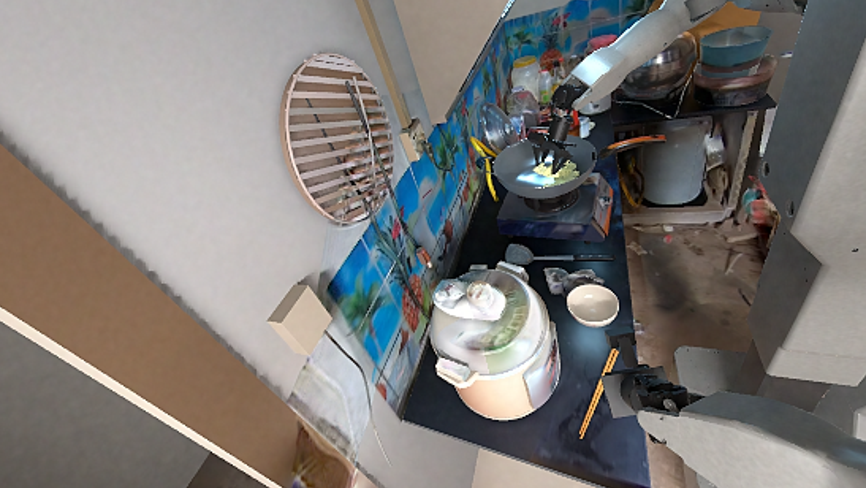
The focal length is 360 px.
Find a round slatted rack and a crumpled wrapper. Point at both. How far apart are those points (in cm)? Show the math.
Round slatted rack: at (298, 148), depth ~ 61.0 cm
Crumpled wrapper: at (564, 287), depth ~ 106.2 cm
Gap in the image plane ~ 71.0 cm
Depth gap = 106.2 - 61.0 = 45.2 cm
Total distance = sqrt(gap in the image plane**2 + depth gap**2) = sqrt(71.0**2 + 45.2**2) = 84.2 cm
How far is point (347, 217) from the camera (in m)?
0.73
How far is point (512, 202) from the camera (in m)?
1.34
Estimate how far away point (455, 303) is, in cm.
79.4
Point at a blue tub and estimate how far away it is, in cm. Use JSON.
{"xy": [733, 53], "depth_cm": 149.9}
